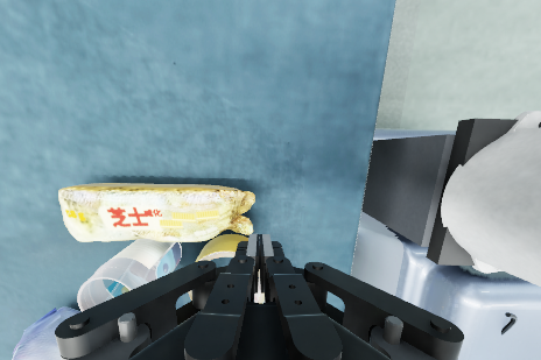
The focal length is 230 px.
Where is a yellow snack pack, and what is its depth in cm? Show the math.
Position in the image: (153, 207)
Edges: (61, 212), (244, 212)
Span in the image = 244 − 61 = 183 px
Physical span ≈ 18.9 cm
Depth = focal length × physical span / span in the image = 230 × 18.9 / 183 = 23.8 cm
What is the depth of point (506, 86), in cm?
93.0
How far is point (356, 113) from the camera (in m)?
0.261
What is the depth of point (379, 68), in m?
0.249
